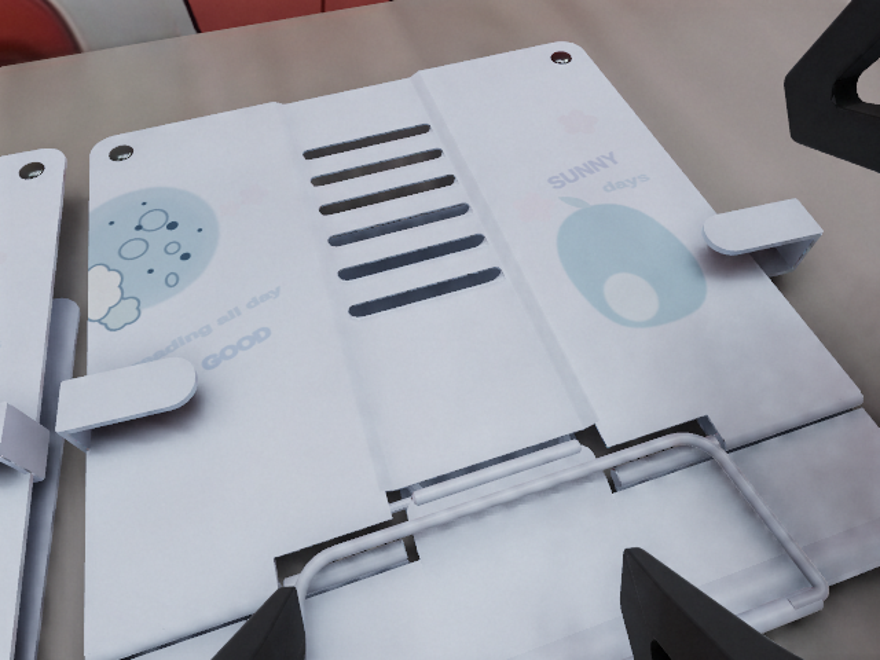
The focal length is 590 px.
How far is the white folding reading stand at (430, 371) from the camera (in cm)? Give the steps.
Actual span ≈ 21.1 cm
Endpoints: (56, 420), (805, 323)
Span in pixels = √((805 - 56)² + (420 - 323)²) = 755 px
Distance from the camera = focal length × actual span / span in pixels = 590 × 21.1 / 755 = 16.5 cm
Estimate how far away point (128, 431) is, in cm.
16.2
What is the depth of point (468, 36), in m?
0.307
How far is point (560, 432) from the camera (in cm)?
16.1
